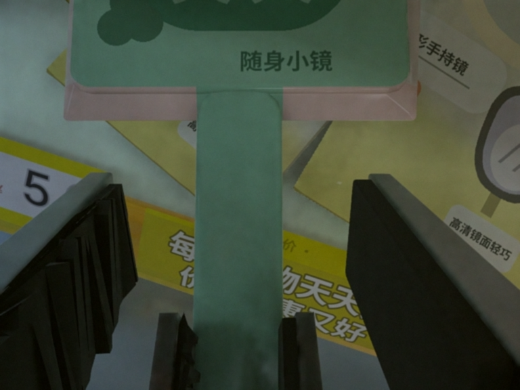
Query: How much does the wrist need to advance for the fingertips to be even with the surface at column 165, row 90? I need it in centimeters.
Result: Around 4.5 centimeters.
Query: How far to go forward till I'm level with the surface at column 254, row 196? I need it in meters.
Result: Around 0.032 meters.
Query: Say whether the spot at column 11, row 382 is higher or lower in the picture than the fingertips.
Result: Lower.
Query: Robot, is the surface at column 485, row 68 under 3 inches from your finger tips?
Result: No.
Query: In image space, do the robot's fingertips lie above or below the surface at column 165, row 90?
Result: Below.
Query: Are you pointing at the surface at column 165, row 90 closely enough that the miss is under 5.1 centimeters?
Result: Yes.
